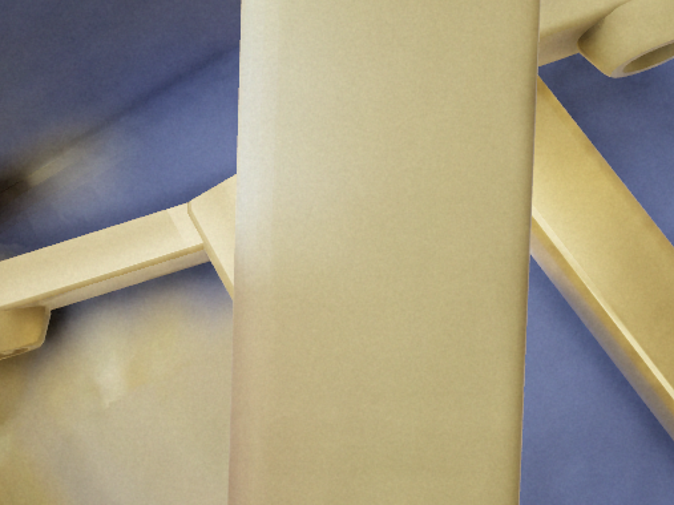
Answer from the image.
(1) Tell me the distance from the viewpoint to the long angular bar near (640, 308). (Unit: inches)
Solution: About 8.8 inches.
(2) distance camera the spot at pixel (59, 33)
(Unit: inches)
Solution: About 8.5 inches.
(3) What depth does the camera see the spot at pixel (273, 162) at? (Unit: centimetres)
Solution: About 7.7 centimetres.
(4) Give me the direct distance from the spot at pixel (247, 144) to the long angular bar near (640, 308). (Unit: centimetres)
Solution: About 18.2 centimetres.
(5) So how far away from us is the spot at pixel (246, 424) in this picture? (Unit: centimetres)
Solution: About 7.7 centimetres.
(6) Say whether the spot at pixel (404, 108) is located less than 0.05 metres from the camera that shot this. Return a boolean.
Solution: False
